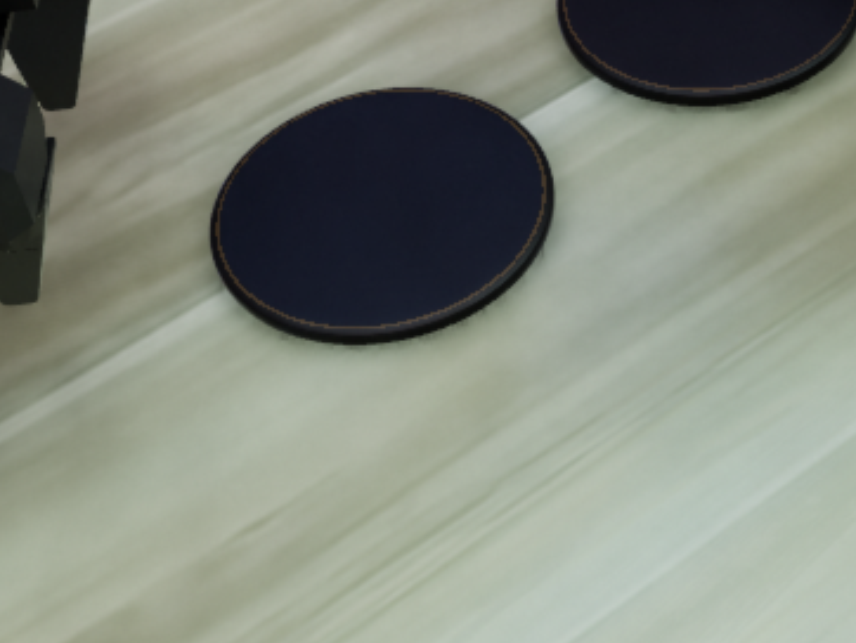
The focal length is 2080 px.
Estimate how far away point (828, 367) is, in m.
0.62
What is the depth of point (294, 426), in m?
0.62
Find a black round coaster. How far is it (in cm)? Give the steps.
Position in the image: (329, 223)
Edge pixels: (217, 270), (548, 160)
Apparent size = sqrt((548 - 217)**2 + (270 - 160)**2) = 349 px
Actual size ~ 11.2 cm
Distance from the camera = focal length * actual size / apparent size = 2080 * 11.2 / 349 = 66.8 cm
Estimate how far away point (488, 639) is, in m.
0.56
